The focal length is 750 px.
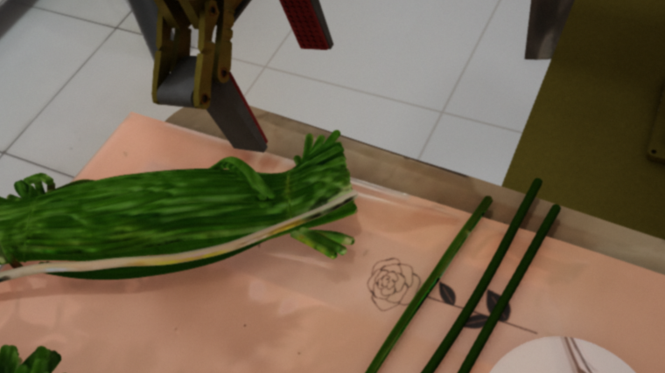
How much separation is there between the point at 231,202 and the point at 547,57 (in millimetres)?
1099

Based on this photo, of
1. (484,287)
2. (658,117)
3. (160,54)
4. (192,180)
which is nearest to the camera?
(160,54)

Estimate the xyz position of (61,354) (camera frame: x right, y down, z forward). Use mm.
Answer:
(-206, 128, 570)

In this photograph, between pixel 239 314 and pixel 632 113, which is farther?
pixel 632 113

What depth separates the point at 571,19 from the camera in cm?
116.4

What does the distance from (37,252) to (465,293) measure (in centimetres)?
33.2

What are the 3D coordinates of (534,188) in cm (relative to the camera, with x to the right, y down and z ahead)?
(15.9, 0.1, 59.3)

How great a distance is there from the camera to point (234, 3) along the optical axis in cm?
39.3

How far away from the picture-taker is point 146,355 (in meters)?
0.559

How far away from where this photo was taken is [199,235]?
56.9 cm

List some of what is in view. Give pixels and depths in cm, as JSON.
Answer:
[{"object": "long green stem", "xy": [379, 358], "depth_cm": 52.6}, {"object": "green leaf", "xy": [36, 360], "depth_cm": 48.6}, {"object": "dark green stem", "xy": [481, 287], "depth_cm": 54.8}]

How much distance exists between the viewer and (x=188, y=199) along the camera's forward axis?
1.894 ft

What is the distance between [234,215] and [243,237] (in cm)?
1.8

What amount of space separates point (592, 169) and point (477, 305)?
51.4 cm

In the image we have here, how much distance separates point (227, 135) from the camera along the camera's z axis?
17.44 inches

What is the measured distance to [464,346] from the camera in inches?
20.92

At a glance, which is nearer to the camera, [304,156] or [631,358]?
[631,358]

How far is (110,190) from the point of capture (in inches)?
23.29
